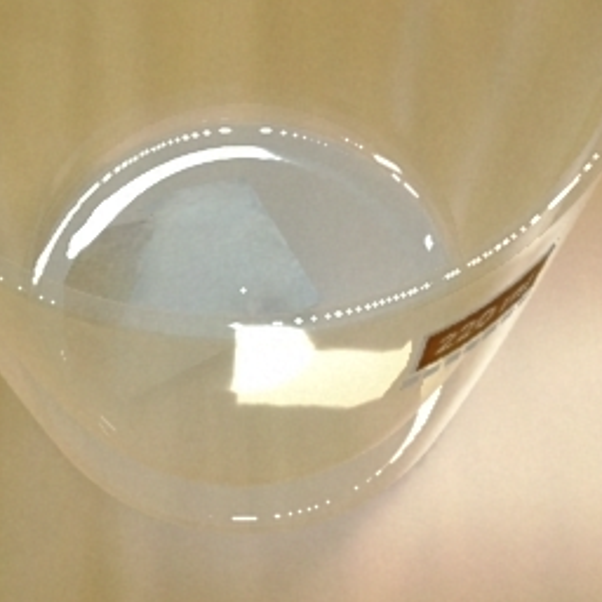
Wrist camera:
Tell me how far into the scene the point at (525, 346) sits, measured from the camera. (Unit: centimeters) Just the number. Answer: 19.7
From the camera, how far is the point at (137, 530) in centimeters? Just the number. Answer: 18.6
So how far is the point at (525, 346) from the point at (137, 530) in centimeters? Just the number. Answer: 5.8
What depth would a depth sensor at the camera report for the point at (532, 351) in centimeters? Just the number. Answer: 19.7
Let me know the depth of the point at (596, 318). (Unit: centimeters) Just the number. Answer: 19.9
